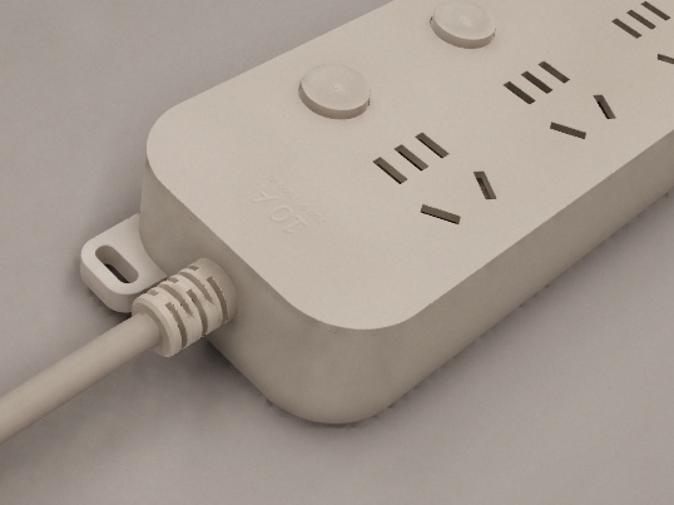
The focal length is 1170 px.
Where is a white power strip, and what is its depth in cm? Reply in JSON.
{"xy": [390, 221], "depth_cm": 22.4}
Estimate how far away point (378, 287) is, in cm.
21.2
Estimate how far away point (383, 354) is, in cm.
21.3
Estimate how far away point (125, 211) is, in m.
0.256
